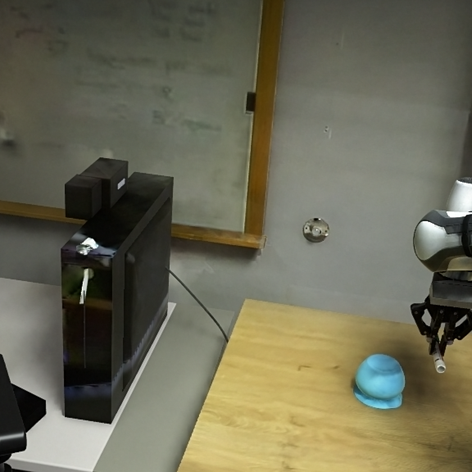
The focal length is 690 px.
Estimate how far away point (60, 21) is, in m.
1.848
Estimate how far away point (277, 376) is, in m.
1.451
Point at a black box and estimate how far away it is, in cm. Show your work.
Position in the image: (116, 299)
Edges: (107, 423), (118, 200)
Apparent span = √((118 − 107)² + (423 − 200)²) = 223 px
Physical span ≈ 49.3 cm
Depth = focal length × physical span ÷ apparent span = 690 × 49.3 ÷ 223 = 152.5 cm
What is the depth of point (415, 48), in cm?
179.0
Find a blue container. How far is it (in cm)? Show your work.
Position in the image: (374, 379)
Edges: (375, 407), (384, 354)
Apparent span = √((384 − 375)² + (407 − 354)²) = 54 px
Physical span ≈ 10.9 cm
Depth = focal length × physical span ÷ apparent span = 690 × 10.9 ÷ 54 = 139.3 cm
